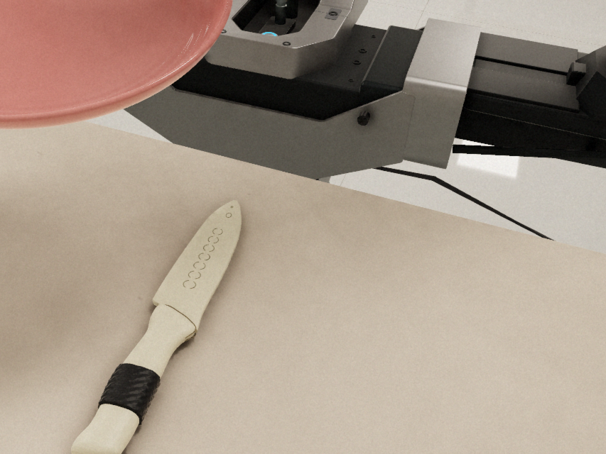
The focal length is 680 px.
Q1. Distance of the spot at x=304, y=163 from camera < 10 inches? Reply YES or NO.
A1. NO

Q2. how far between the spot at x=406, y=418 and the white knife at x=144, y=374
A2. 5 inches

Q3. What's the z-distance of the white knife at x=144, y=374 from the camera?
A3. 13 inches

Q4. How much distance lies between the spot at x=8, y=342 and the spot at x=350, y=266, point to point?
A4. 8 inches

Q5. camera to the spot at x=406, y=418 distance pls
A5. 13 inches

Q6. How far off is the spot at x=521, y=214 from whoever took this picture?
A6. 70 inches

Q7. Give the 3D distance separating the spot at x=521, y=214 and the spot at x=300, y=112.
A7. 51 inches

